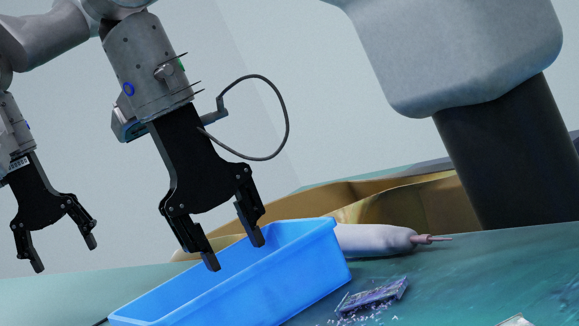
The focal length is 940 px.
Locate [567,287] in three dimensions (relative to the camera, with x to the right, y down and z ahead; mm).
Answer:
(207, 93, 704)

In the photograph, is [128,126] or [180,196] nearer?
[180,196]

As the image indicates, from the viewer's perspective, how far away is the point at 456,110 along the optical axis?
1.001m

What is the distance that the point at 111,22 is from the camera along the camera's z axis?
0.862 meters

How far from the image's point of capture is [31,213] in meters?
1.227

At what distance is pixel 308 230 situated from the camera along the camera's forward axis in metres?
1.026

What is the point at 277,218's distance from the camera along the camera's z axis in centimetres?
172.8

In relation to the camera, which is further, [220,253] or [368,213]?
[368,213]

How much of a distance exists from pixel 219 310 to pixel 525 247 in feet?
0.968

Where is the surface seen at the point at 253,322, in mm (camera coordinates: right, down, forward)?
(-36, 157, 927)

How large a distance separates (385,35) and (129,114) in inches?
11.33

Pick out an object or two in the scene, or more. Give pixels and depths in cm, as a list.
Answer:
- off-white power screwdriver (365, 241): 101.2 cm

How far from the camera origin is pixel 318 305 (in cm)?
94.9

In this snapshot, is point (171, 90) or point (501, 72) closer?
point (171, 90)

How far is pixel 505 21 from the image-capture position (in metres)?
0.949

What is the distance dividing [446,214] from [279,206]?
465 millimetres

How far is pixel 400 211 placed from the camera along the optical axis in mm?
1273

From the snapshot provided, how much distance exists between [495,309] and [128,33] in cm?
38.8
